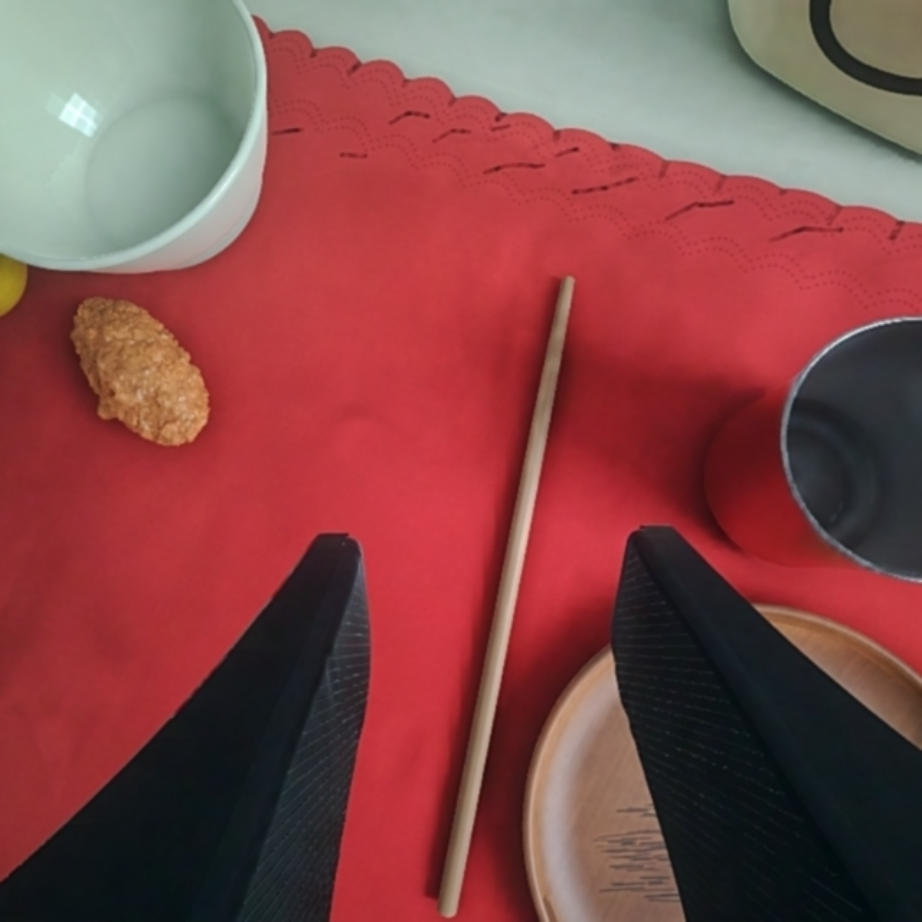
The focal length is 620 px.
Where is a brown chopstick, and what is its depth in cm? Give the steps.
Location: (525, 519)
Endpoints: (445, 916), (569, 276)
Span in the image = √((569 - 445)² + (916 - 276)²) = 652 px
True span ≈ 23.8 cm
Distance = focal length × true span / span in the image = 620 × 23.8 / 652 = 22.6 cm
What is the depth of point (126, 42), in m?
0.260
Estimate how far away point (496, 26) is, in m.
0.277
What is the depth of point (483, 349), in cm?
25.3
